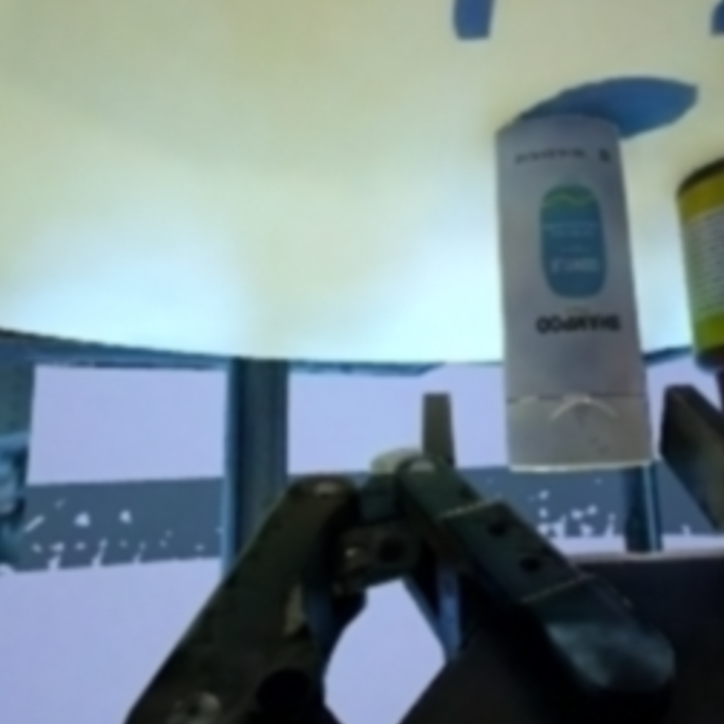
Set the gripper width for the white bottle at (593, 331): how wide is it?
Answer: Around 0.04 metres
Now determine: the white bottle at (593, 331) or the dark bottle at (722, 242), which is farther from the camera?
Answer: The dark bottle
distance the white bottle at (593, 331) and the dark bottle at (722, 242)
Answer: Around 0.08 metres
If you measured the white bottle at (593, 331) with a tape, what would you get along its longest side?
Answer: Around 0.10 metres
